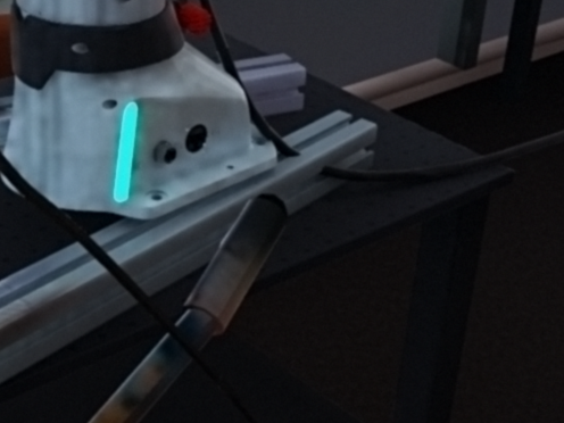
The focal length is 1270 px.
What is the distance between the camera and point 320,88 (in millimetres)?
1322

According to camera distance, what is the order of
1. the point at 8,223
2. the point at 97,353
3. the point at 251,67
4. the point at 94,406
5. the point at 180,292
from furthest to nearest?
the point at 94,406, the point at 251,67, the point at 8,223, the point at 180,292, the point at 97,353

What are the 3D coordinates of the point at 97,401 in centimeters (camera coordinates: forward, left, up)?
(142.2, 20.8, -21.4)

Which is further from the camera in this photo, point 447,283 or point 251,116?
point 447,283

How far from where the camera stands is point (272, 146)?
104.7 centimetres

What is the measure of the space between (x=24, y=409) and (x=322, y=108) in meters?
0.476

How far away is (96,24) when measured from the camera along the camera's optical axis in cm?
89.3

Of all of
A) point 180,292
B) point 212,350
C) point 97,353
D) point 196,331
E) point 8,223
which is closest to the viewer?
point 196,331

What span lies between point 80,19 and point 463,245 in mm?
467

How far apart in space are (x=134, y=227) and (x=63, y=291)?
10.2cm

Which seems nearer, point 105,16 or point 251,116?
point 105,16

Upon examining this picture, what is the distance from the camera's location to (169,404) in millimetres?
1429

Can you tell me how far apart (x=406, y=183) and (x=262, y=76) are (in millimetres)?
185

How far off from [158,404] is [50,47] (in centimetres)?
62.6

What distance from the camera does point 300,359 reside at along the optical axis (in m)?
2.188

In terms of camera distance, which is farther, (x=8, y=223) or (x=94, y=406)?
(x=94, y=406)

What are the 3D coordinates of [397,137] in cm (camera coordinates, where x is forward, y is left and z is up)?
(123.1, -11.2, 7.2)

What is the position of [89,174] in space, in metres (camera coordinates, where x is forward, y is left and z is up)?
(0.935, 0.143, 0.027)

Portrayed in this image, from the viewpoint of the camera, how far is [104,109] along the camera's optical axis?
916mm

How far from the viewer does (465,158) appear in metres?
1.201

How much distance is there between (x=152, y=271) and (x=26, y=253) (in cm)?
11.2

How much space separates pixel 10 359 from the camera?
83.6cm

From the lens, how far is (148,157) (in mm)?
951
